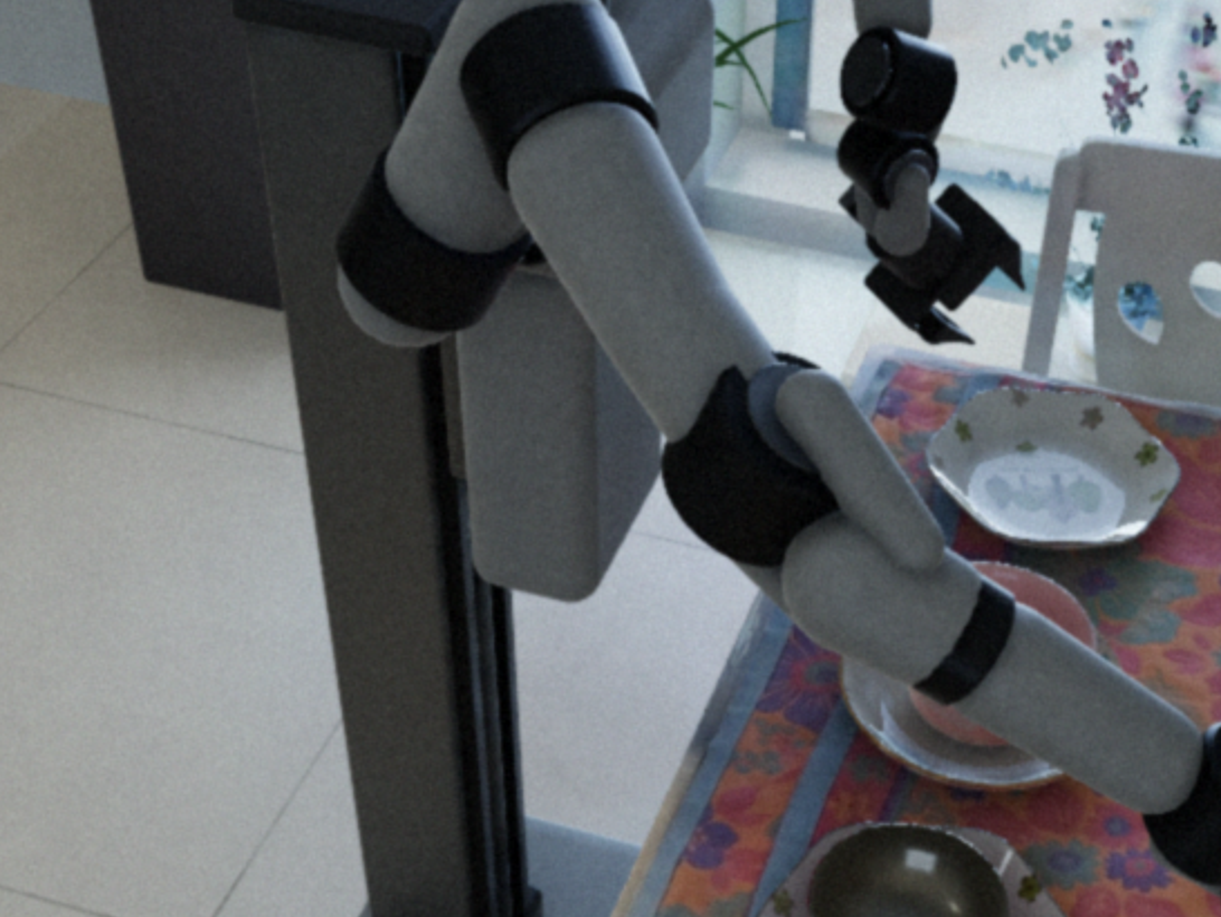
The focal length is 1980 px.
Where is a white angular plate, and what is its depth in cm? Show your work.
Position in the image: (1023, 455)
Edge pixels: (928, 468), (1180, 468)
Span in the image = 1180 − 928 = 252 px
True span ≈ 20.2 cm
Depth = focal length × true span / span in the image = 1980 × 20.2 / 252 = 158.7 cm
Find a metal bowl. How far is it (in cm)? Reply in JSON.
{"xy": [895, 904], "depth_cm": 125.2}
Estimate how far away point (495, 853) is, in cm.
171.4
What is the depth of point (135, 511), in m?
2.647
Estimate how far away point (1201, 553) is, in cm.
155.9
